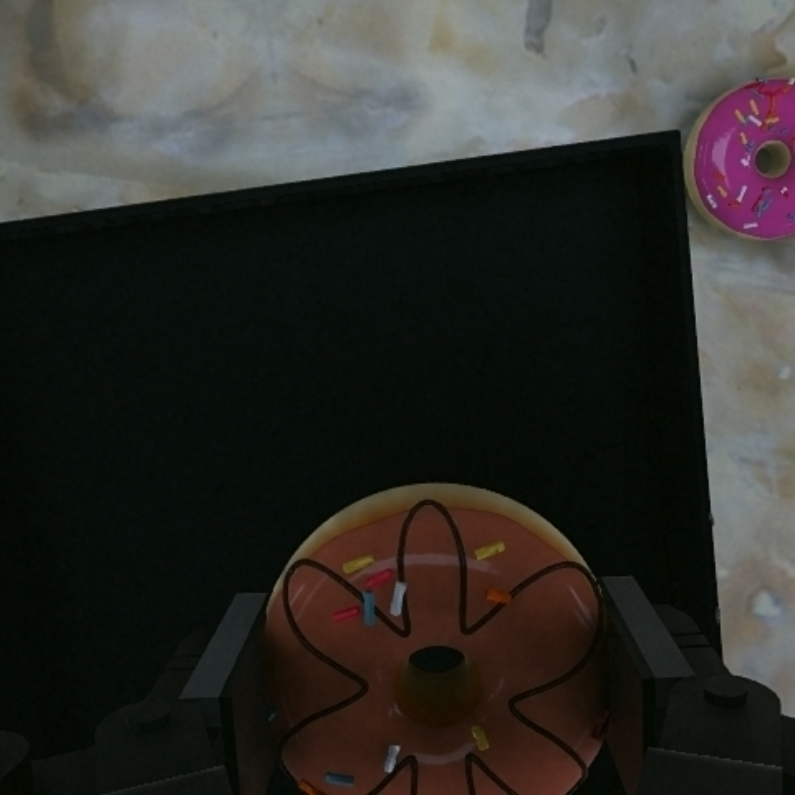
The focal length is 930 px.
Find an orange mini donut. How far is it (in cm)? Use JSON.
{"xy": [404, 555], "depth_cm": 13.0}
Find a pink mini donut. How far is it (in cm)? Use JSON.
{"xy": [775, 202], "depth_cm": 31.9}
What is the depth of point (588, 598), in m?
0.134
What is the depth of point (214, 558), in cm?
21.1
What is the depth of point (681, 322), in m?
0.177
